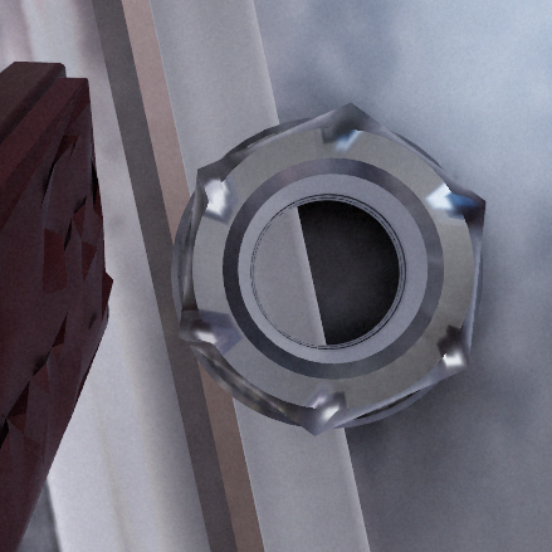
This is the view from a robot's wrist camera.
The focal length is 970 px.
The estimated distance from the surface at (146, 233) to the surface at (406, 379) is 14.7 inches.
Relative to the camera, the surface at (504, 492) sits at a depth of 4.0 inches.
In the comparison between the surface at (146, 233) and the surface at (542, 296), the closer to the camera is the surface at (542, 296).
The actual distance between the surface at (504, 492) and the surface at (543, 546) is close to 0.3 inches.
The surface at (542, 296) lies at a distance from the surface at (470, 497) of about 0.9 inches.
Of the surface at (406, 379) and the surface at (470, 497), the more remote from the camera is the surface at (470, 497).
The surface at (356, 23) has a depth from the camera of 4.0 inches.
